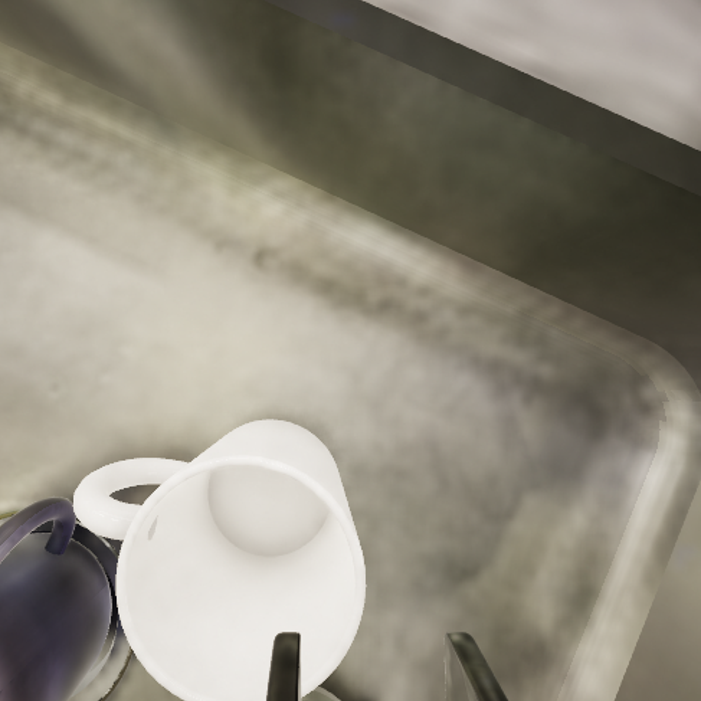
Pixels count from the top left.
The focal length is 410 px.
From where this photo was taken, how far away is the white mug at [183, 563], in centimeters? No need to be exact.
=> 17
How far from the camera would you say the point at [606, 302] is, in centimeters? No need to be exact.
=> 19
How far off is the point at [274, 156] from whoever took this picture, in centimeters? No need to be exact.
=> 18
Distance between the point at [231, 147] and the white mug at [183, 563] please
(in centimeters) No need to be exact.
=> 19
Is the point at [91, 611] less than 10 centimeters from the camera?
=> nope
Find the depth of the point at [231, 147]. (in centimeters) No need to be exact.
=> 19
